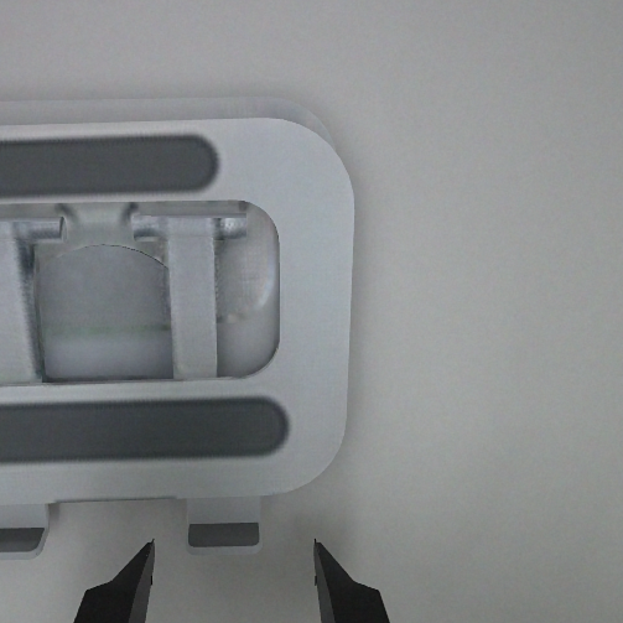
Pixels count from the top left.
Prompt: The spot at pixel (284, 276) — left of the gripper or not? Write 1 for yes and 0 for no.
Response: 0

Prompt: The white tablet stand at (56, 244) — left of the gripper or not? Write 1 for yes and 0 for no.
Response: 1

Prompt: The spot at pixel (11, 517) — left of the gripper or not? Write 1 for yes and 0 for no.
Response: 1

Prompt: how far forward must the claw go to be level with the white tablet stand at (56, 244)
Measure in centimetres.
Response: Close to 2.7 centimetres.

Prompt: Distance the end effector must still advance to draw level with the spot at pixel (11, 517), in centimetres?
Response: Around 1.4 centimetres forward.

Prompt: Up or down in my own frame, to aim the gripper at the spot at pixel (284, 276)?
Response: It's up.

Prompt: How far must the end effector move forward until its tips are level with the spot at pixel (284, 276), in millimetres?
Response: 16 millimetres forward.

